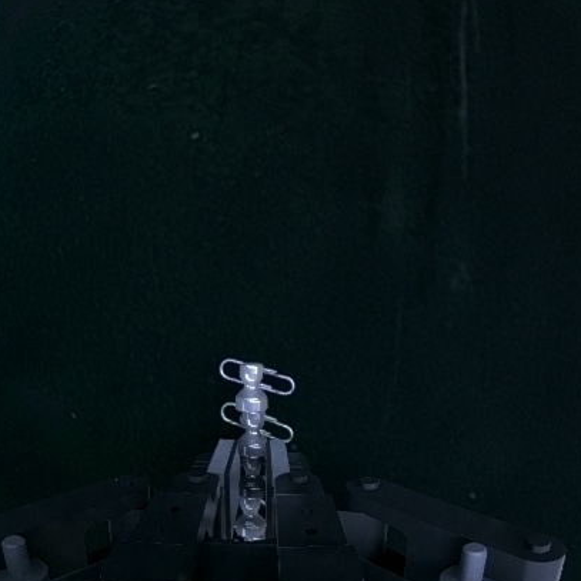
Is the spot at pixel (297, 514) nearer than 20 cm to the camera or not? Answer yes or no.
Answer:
Yes
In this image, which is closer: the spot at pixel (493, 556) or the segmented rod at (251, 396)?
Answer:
The spot at pixel (493, 556)
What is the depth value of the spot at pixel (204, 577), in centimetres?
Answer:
6.7 cm
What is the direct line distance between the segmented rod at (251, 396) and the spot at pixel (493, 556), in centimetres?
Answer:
9.4 cm
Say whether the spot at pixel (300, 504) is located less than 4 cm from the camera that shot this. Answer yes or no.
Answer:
No
